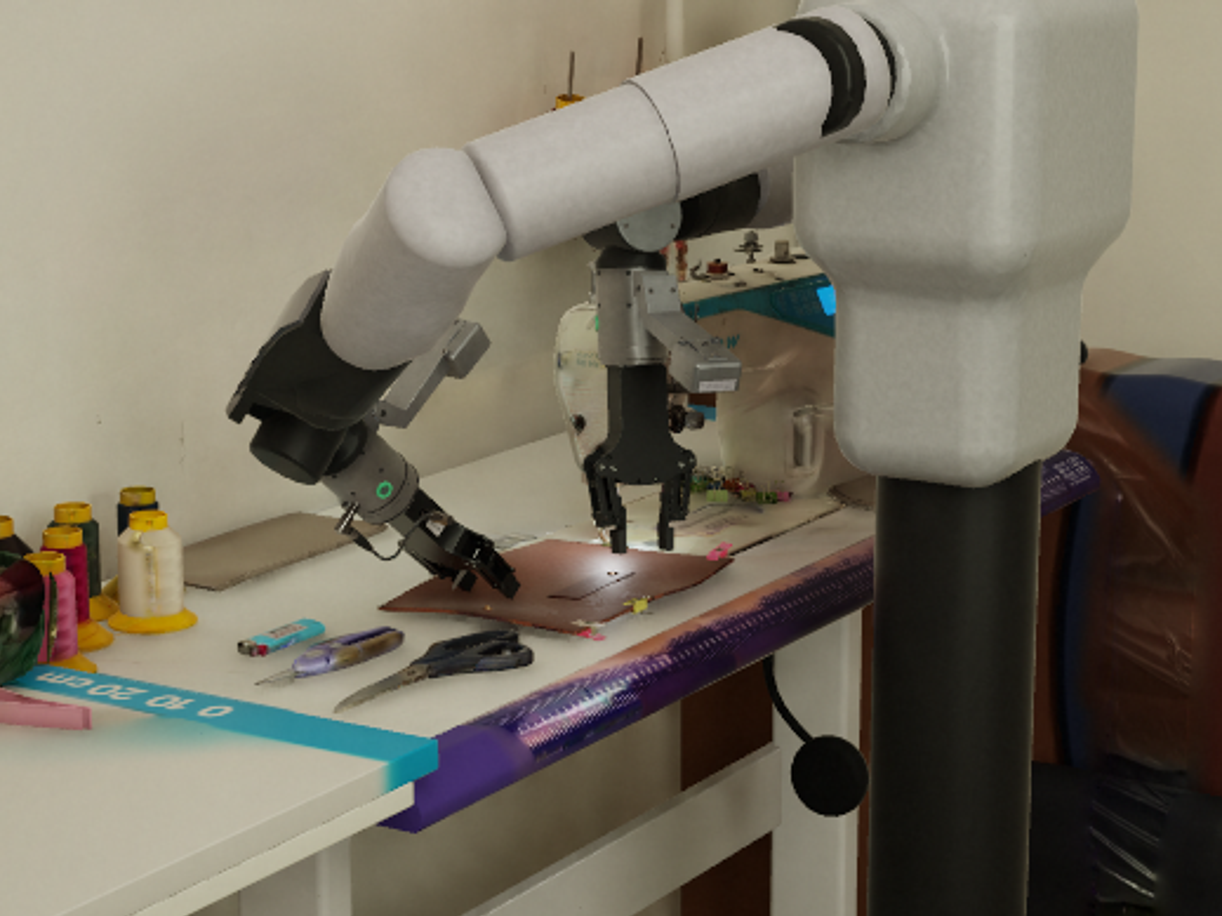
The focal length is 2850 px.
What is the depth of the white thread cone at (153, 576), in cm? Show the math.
Physical size ≈ 10.0 cm
Edge pixels: (153, 511), (153, 633)
Apparent size = 633 − 511 = 122 px
Distance from the camera = focal length × physical size ÷ apparent size = 2850 × 10.0 ÷ 122 = 233.6 cm
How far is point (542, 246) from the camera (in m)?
1.90
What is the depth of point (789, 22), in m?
1.95
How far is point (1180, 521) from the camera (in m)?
2.99
